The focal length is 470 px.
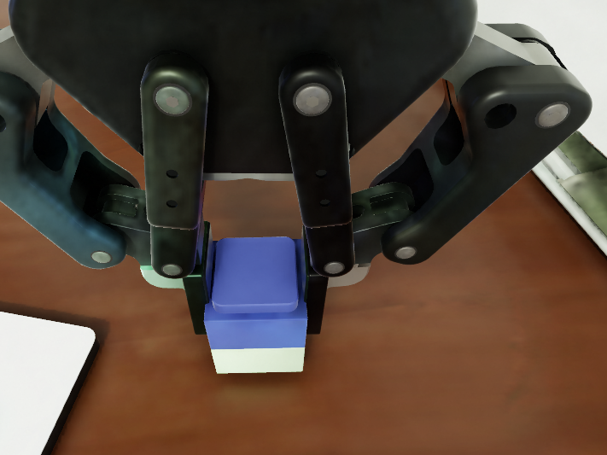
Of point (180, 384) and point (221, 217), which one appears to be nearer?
point (180, 384)

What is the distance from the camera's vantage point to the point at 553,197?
0.819 ft

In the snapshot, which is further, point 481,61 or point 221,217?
point 221,217

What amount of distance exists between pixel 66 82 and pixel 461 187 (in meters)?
0.086

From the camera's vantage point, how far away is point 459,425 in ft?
0.560

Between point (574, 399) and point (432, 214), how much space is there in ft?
0.379

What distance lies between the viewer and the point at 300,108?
0.084 metres

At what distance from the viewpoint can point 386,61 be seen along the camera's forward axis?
86 mm

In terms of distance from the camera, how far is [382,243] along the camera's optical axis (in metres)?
0.126

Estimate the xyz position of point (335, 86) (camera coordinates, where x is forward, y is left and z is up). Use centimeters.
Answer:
(8.2, -0.6, 2.5)

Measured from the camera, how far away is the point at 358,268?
0.454ft

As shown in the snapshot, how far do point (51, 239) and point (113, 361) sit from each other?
0.081 meters

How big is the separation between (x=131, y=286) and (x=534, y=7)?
24.4cm

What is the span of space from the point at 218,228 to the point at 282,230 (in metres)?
0.031

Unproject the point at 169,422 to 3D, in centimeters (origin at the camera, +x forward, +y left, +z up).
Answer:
(16.3, 4.8, -7.0)

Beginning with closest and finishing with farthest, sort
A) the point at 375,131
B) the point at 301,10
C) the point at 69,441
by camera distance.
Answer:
the point at 301,10 < the point at 375,131 < the point at 69,441

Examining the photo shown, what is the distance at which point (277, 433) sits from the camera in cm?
16.4

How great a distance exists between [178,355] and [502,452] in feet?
0.396

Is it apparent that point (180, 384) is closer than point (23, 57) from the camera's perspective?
No

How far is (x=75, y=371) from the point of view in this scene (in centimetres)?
16.5

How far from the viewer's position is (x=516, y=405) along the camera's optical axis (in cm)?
17.7

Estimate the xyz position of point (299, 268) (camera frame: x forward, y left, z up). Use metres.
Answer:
(0.154, 0.002, -0.014)

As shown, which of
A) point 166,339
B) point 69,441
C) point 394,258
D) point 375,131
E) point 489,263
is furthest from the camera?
point 489,263
